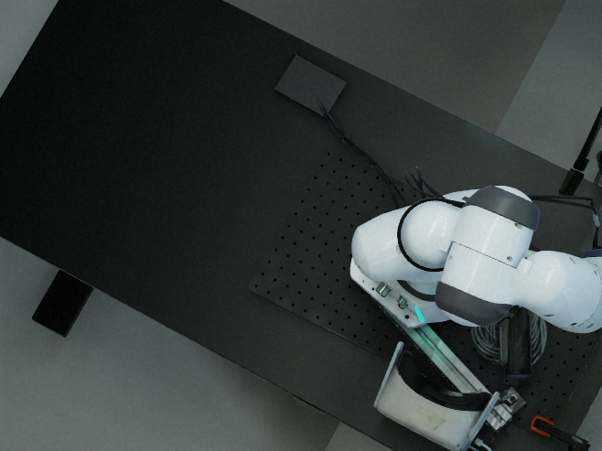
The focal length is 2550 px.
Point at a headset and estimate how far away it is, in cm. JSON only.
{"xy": [393, 401], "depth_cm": 436.4}
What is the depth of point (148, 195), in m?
4.63
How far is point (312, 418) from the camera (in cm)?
526.2
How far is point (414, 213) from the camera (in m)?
3.90
